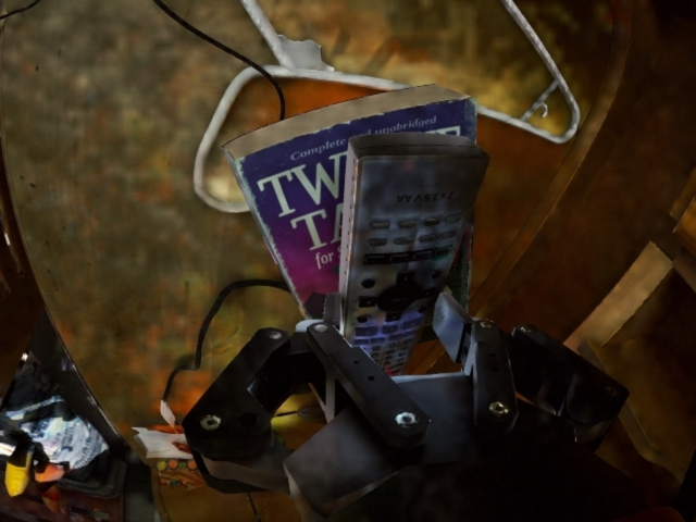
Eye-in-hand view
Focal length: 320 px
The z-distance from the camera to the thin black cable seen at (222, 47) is 11.9 cm.
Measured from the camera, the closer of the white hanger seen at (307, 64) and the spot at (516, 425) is the spot at (516, 425).
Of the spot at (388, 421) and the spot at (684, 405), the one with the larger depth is the spot at (684, 405).
